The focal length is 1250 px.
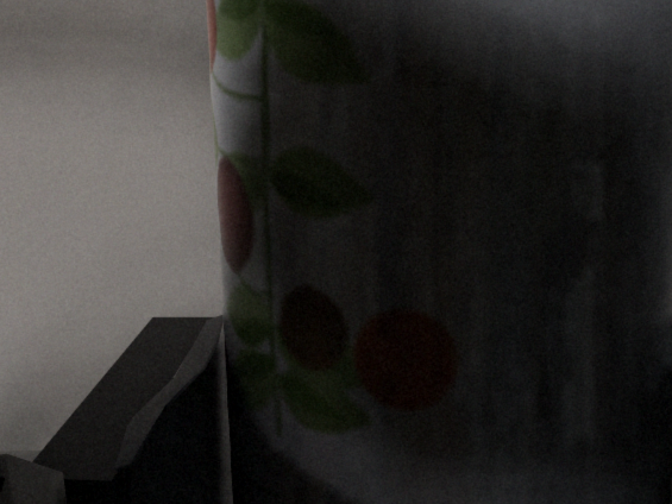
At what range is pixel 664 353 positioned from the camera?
0.098 m

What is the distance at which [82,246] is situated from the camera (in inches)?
6.73

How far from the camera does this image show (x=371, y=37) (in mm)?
85

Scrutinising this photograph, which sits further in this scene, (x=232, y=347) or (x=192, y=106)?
(x=192, y=106)

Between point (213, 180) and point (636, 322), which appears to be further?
point (213, 180)

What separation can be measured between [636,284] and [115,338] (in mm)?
97

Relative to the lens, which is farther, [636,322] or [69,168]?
[69,168]

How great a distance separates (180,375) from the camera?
0.100 m

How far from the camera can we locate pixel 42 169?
0.554ft

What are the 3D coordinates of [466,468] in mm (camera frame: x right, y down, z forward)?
(10, 16, 92)

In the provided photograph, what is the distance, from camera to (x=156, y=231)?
169mm

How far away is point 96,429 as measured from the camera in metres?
0.090

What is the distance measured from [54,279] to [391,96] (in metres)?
0.098

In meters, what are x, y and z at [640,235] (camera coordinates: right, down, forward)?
(0.023, -0.001, 0.092)

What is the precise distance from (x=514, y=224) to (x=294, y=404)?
0.023 m

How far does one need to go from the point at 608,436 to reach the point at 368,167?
0.093ft

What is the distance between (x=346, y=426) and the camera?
94 millimetres

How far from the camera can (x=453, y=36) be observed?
84mm

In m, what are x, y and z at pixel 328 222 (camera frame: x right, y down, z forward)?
(0.000, -0.002, 0.090)
